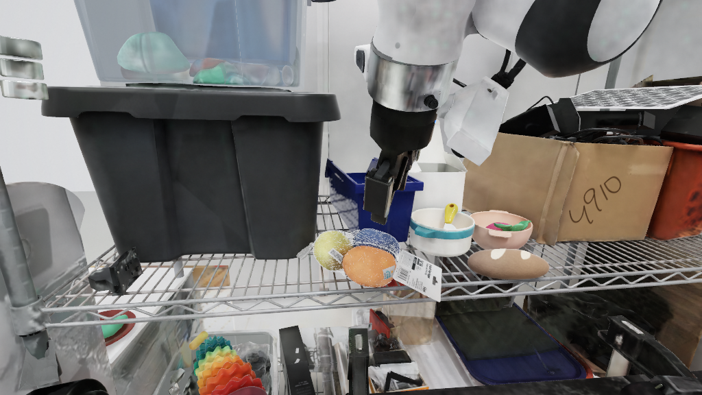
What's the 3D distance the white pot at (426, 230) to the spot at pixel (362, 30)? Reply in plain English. Straight-line distance, the white pot at (426, 230) to the spot at pixel (362, 30): 1.136m.
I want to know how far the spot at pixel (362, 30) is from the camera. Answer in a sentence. The spot at pixel (362, 30) lies at roughly 1.411m from the camera.
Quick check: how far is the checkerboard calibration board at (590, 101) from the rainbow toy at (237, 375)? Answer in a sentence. The rainbow toy at (237, 375) lies at a distance from the checkerboard calibration board at (590, 101) of about 1.102m.
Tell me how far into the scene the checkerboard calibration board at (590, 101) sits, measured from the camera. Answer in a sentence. Relative to the camera, the checkerboard calibration board at (590, 101) sits at a depth of 0.800m.
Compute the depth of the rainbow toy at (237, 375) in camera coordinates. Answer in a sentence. The estimated depth of the rainbow toy at (237, 375) from the camera is 0.793m.
